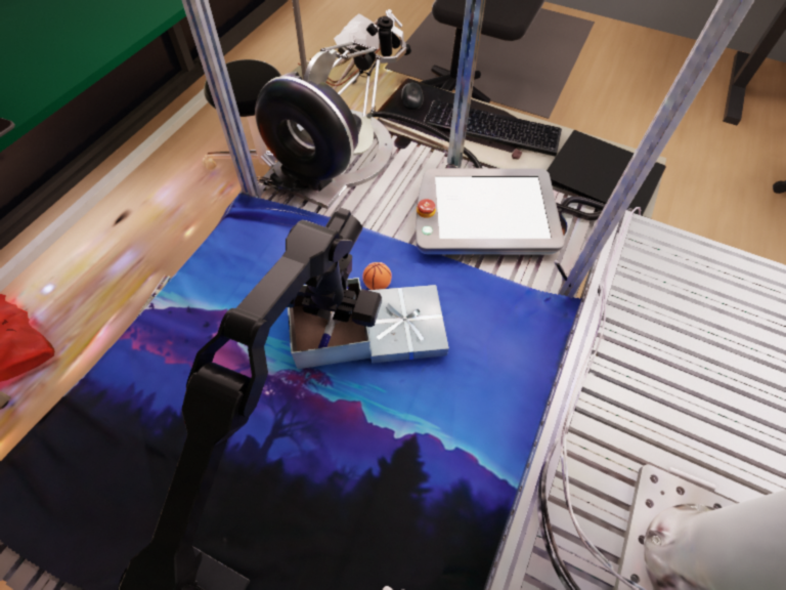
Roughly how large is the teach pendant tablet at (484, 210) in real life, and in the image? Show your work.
Physical span ≈ 32.4 cm
Opposite edges: (416, 210), (557, 211)
Span in the image = √((557 - 416)² + (211 - 210)²) = 141 px
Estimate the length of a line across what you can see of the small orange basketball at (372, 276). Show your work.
Physical span ≈ 6.1 cm
Opposite edges: (362, 276), (391, 276)
Span in the image = 391 - 362 = 29 px
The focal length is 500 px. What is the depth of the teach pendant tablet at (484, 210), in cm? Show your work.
Distance = focal length × physical span / span in the image = 500 × 32.4 / 141 = 114.9 cm
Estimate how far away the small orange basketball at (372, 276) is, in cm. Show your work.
Distance = focal length × physical span / span in the image = 500 × 6.1 / 29 = 105.2 cm
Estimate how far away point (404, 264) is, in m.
1.096
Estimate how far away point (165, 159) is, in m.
2.326
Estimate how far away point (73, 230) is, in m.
2.084
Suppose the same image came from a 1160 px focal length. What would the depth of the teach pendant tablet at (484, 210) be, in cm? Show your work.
Distance = focal length × physical span / span in the image = 1160 × 32.4 / 141 = 266.6 cm
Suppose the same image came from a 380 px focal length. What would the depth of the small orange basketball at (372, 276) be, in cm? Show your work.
Distance = focal length × physical span / span in the image = 380 × 6.1 / 29 = 79.9 cm
